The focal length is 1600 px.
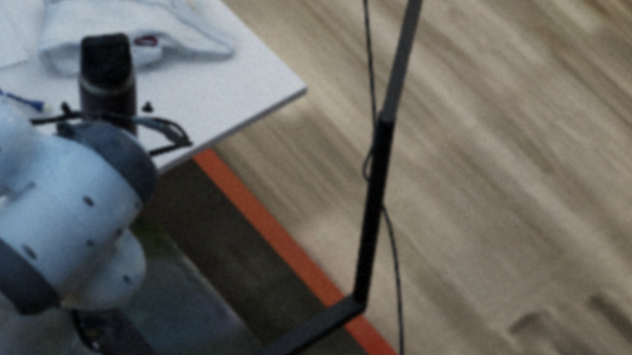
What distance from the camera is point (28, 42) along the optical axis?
2.715 m

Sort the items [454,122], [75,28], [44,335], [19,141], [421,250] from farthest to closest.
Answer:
[454,122] > [421,250] > [75,28] > [44,335] > [19,141]

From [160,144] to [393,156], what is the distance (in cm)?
104.0

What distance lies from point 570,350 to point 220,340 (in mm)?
1137

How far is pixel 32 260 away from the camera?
1.585m

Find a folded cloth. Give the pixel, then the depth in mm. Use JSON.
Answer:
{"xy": [161, 4], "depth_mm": 2707}

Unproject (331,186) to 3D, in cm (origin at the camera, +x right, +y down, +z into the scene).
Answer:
(3.4, 1.9, 347.9)

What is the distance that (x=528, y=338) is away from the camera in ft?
10.697

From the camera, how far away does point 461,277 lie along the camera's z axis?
3.346 metres

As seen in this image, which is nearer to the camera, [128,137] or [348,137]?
[128,137]

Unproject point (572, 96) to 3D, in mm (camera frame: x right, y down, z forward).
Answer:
(597, -190, 3692)

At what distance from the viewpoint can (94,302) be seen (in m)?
1.698

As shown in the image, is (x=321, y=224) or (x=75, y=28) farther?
(x=321, y=224)

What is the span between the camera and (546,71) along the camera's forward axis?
12.255 feet

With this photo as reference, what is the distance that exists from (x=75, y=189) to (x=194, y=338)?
29.98 inches

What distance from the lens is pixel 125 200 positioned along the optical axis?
1.625 m

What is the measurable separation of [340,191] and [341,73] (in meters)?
0.347

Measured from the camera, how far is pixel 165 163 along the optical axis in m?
2.569
